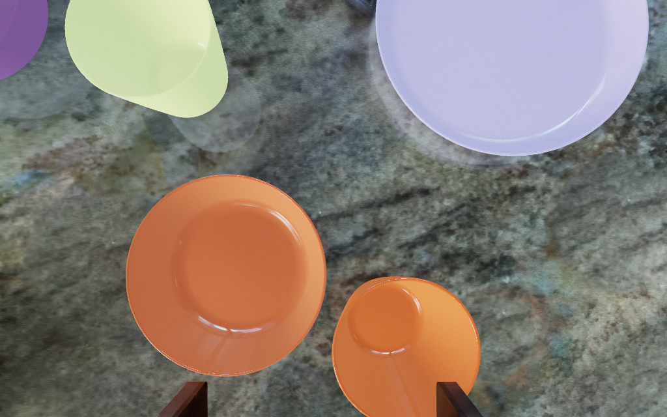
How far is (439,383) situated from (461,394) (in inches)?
0.43

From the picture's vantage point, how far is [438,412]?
0.158 metres

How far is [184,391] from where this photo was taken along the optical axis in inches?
5.91

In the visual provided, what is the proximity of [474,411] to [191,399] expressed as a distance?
91 millimetres

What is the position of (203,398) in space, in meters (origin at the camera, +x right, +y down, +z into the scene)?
(-0.047, 0.068, 0.156)

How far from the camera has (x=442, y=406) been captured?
153 millimetres

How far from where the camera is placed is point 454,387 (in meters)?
0.154

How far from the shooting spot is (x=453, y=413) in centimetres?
14.0

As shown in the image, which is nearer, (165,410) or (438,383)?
(165,410)

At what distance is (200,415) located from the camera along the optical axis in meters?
0.152

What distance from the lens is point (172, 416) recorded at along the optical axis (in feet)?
0.432

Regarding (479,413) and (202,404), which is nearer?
(479,413)

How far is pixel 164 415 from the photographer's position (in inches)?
5.20

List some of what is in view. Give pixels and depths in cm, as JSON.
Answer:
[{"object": "orange bowl", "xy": [215, 249], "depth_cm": 30.4}]

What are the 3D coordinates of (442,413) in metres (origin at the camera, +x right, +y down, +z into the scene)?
(0.038, 0.072, 0.153)

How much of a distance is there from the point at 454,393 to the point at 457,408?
0.012 metres
